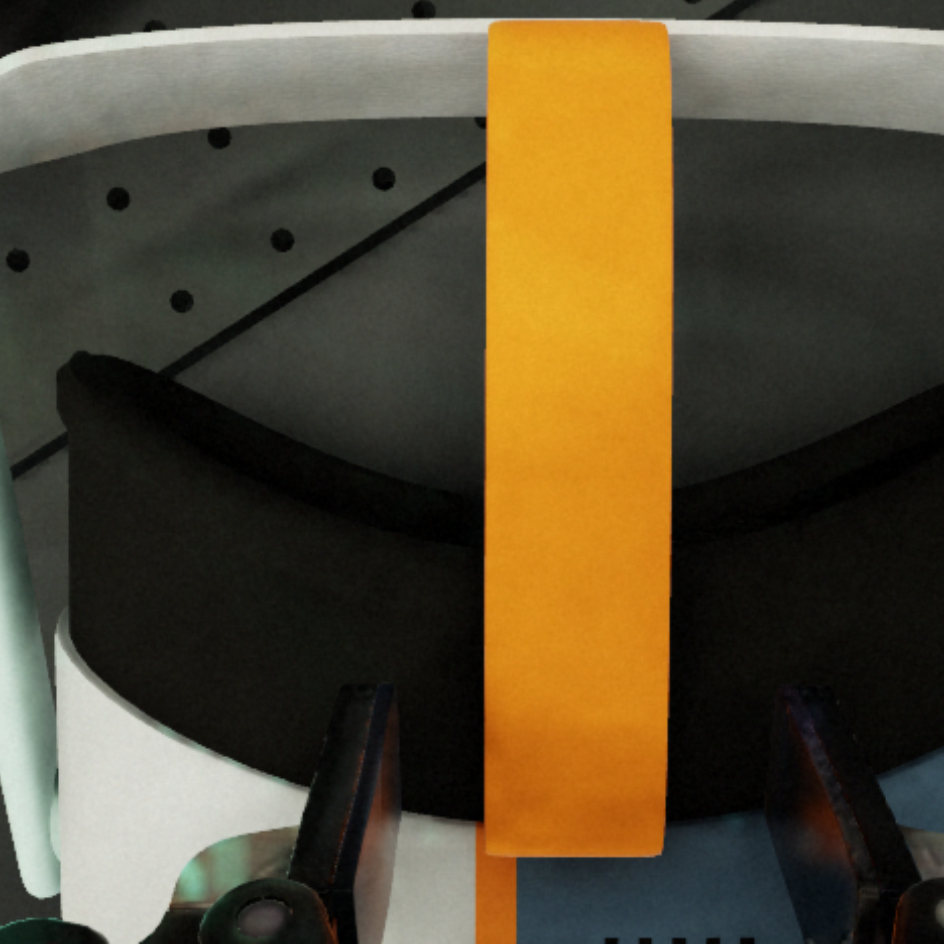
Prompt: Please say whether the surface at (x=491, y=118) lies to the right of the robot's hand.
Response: no

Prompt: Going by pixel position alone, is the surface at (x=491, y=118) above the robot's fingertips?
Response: yes

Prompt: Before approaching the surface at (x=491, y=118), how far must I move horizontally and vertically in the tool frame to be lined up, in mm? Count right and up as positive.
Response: [-12, 77]

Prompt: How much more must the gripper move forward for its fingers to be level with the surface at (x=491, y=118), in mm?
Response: 32

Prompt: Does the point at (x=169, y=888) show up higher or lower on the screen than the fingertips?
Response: lower

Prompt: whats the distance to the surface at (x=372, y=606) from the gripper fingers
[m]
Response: 0.04

